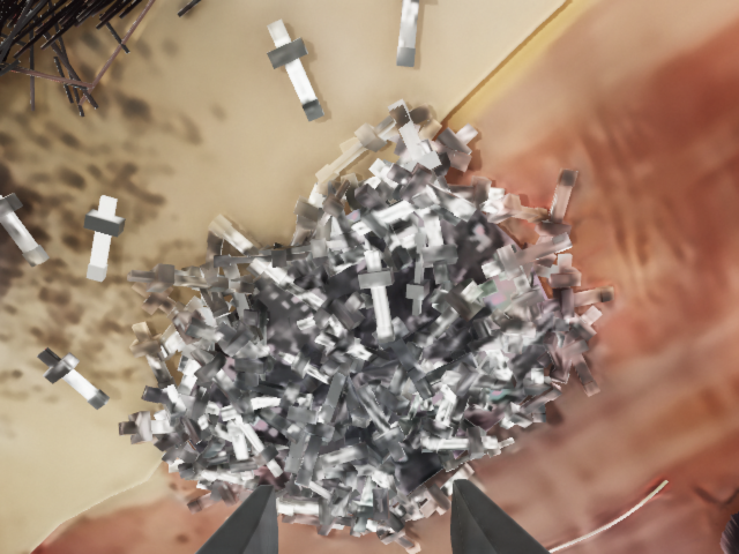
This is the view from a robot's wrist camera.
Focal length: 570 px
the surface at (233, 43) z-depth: 4.4 inches
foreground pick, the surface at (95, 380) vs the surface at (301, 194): the surface at (301, 194)
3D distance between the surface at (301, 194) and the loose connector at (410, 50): 1.5 inches
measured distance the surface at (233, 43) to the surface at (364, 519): 4.9 inches
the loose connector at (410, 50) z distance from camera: 4.4 inches
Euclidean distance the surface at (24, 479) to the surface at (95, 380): 1.6 inches
